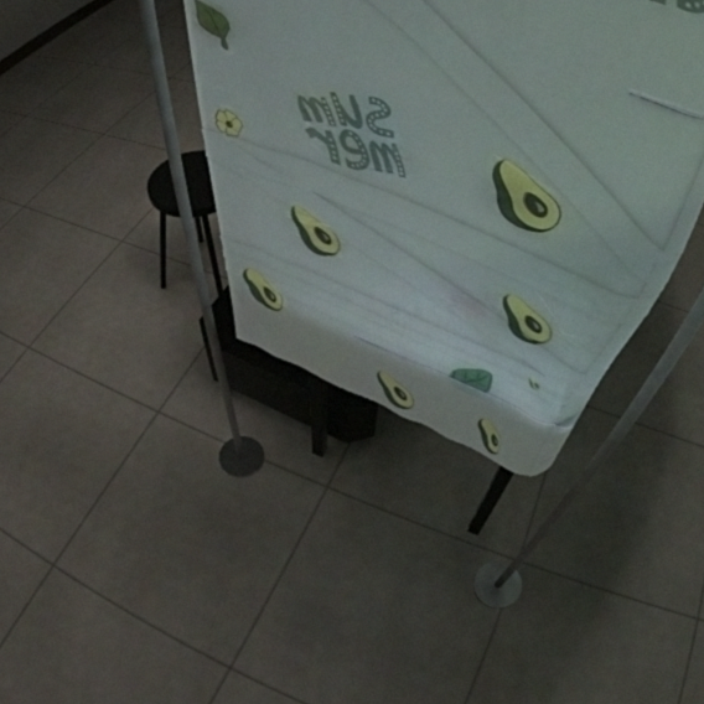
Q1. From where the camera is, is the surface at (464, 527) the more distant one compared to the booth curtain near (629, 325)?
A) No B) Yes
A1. B) Yes

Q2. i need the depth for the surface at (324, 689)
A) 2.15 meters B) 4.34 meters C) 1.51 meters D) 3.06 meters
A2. C) 1.51 meters

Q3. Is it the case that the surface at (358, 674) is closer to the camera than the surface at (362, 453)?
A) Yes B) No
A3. A) Yes

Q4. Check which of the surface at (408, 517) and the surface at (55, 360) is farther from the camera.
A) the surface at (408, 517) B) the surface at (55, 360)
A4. B) the surface at (55, 360)

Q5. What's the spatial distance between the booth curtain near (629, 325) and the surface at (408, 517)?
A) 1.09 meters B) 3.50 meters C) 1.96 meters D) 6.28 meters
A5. A) 1.09 meters

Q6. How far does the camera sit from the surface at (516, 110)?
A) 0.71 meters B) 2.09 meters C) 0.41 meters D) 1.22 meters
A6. A) 0.71 meters

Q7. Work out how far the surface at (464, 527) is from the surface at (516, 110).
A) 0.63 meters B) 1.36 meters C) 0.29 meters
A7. B) 1.36 meters

